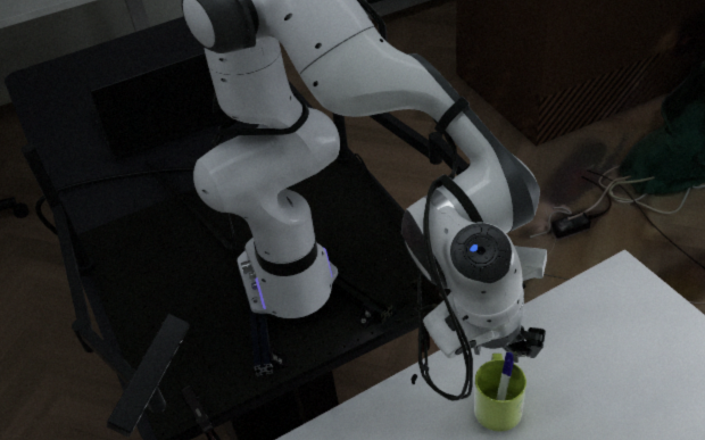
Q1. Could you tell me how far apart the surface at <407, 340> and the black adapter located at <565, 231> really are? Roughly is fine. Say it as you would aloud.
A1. sixty-eight centimetres

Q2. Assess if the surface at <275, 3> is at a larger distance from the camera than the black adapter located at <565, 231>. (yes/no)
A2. no

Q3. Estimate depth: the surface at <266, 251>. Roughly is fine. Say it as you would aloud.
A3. one hundred thirty-seven centimetres

